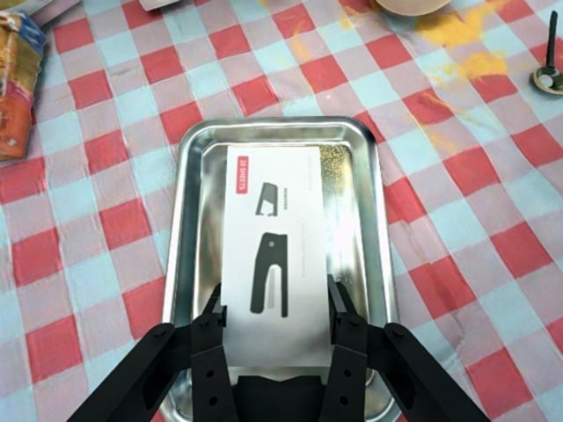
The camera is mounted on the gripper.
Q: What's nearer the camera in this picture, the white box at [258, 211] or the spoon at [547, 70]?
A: The white box is closer.
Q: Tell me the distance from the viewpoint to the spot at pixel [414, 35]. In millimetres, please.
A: Depth: 242 millimetres.
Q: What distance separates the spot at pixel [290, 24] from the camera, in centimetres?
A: Around 24.7 centimetres.
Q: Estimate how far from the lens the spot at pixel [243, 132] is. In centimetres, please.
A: It's about 20.3 centimetres away.
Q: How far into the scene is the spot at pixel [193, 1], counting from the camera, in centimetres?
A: Somewhere near 25.0 centimetres.
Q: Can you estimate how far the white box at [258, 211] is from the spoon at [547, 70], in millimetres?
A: ~350 millimetres
